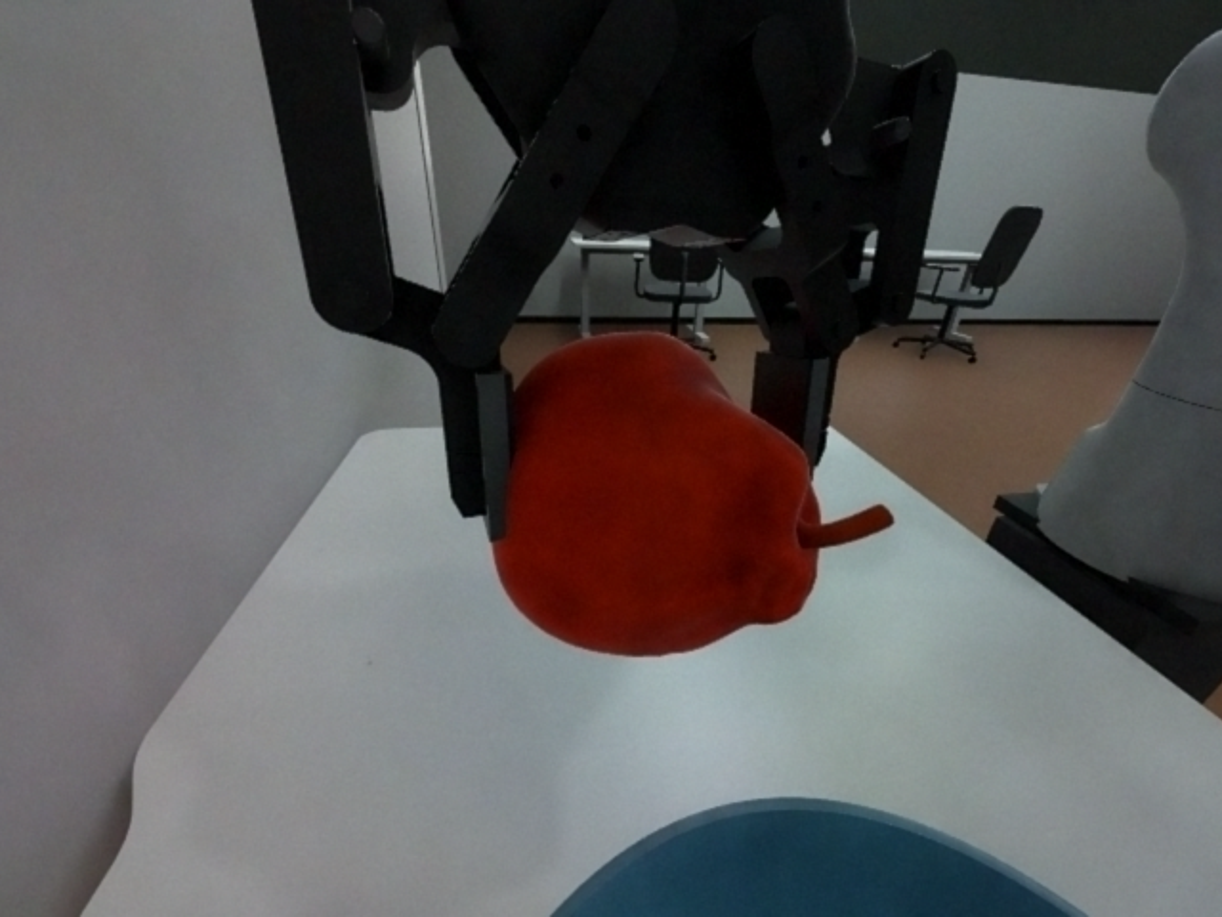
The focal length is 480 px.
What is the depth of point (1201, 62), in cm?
33.4
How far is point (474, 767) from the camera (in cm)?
24.6
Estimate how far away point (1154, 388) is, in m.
0.37
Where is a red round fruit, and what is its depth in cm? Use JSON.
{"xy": [657, 480], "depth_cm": 9.2}
